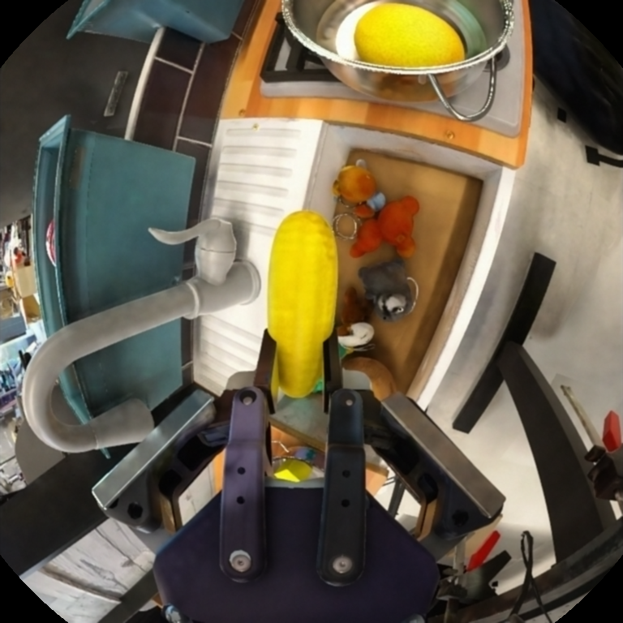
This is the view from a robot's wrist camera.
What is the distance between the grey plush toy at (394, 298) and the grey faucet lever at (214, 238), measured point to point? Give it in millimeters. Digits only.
168
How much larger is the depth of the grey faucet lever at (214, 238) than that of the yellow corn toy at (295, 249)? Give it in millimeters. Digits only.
77
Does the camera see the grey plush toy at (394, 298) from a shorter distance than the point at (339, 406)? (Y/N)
N.
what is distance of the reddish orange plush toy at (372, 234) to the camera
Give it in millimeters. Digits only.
249
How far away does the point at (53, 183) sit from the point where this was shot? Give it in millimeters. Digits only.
131
